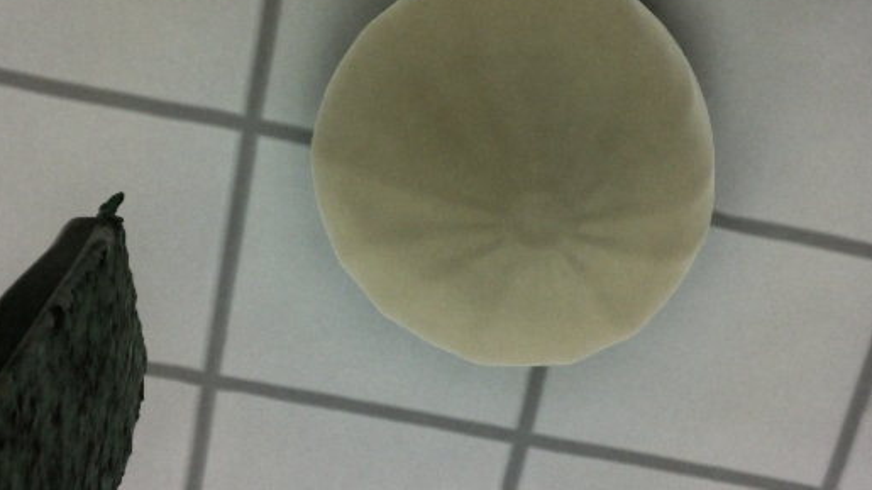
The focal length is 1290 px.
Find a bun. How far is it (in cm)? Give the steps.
Location: (505, 136)
Opposite edges: (333, 249), (697, 80)
Size in the image = √((697 − 333)² + (249 − 80)²) = 401 px
Physical size ≈ 4.8 cm
Distance from the camera = focal length × physical size ÷ size in the image = 1290 × 4.8 ÷ 401 = 15.4 cm
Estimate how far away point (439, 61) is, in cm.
14.6
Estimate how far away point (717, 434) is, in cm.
19.5
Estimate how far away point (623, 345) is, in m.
0.191
